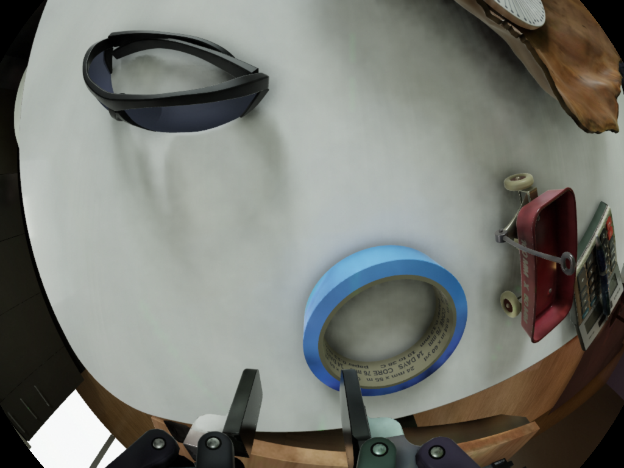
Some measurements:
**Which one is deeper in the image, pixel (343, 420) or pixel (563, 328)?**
Pixel (563, 328).

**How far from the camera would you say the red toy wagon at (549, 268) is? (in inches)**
About 4 inches.

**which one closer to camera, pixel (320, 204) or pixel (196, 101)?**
Pixel (196, 101).

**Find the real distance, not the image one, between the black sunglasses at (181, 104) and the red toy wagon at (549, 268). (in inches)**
About 9 inches.

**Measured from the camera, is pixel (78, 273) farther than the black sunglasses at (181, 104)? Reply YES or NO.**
YES.

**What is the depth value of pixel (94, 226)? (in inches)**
About 5 inches.

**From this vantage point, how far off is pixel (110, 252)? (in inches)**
About 5 inches.

